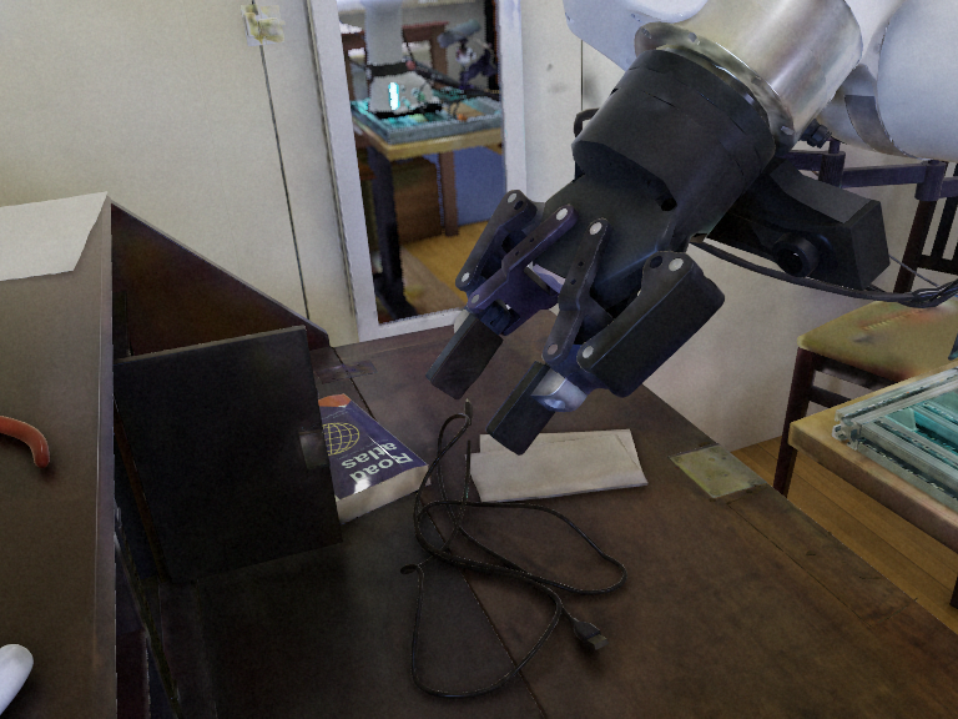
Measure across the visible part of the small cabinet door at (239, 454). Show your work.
Physical size ≈ 15.1 cm
Edge pixels: (138, 473), (324, 439)
Size in the image = √((324 − 138)² + (473 − 439)²) = 189 px
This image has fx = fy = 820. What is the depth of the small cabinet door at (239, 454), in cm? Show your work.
Distance = focal length × physical size / size in the image = 820 × 15.1 / 189 = 65.5 cm
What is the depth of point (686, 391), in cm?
208.7
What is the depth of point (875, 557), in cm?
185.5
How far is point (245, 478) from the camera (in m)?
0.70
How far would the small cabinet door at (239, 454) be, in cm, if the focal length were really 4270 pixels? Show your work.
Distance = focal length × physical size / size in the image = 4270 × 15.1 / 189 = 341.1 cm
